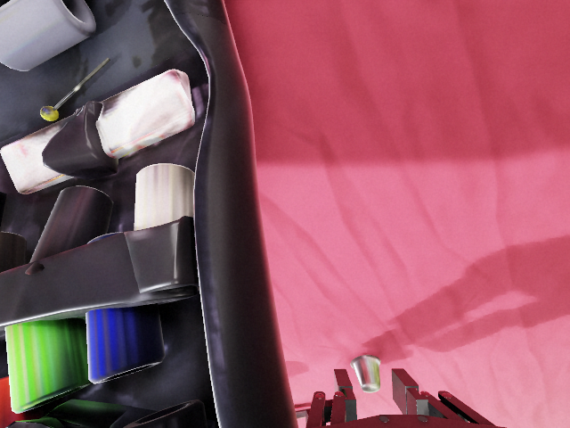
What's the left-right, up-down, front-back correction to get the jaws on the spot at (477, 339) (cm)? A rough figure will do.
I'd say 7 centimeters to the right, 3 centimeters up and 1 centimeter forward.

I need to line up with the spot at (380, 355). How far sideways (cm)? A rough figure will do.
1 centimeter to the right or so.

Which way is the spot at (393, 366) from the gripper, left or right?
Going by the photo, right.

